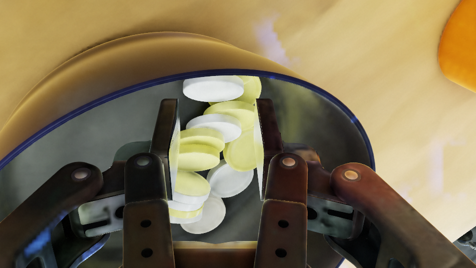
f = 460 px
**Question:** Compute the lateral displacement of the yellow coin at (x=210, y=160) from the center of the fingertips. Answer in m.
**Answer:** 0.004 to the left

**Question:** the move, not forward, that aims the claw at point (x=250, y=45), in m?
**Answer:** 0.016 to the right, 0.014 up

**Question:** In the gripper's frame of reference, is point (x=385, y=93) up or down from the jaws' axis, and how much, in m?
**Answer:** 0.034 down

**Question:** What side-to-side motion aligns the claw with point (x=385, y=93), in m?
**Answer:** 0.099 to the right

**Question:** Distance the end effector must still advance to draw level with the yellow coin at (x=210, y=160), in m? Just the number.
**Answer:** 0.017

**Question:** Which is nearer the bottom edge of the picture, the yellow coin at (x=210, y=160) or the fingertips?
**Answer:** the yellow coin at (x=210, y=160)

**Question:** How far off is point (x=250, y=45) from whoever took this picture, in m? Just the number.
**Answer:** 0.217

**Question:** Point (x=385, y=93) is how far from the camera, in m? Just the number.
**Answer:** 0.270

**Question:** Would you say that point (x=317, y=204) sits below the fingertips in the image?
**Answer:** yes

